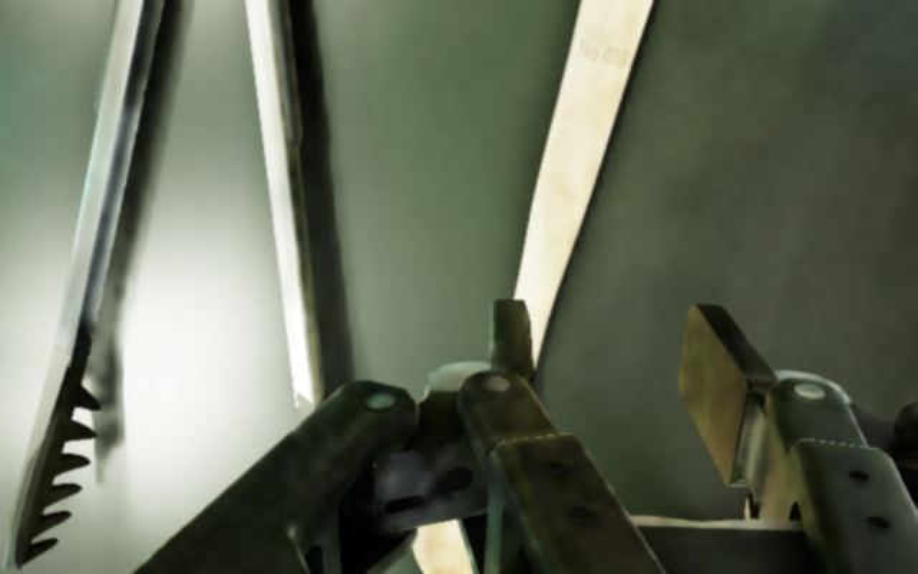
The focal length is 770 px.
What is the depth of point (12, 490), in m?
0.313
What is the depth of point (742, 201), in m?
0.266
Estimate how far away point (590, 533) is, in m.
0.085
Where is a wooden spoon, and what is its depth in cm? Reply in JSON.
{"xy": [581, 112], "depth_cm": 24.5}
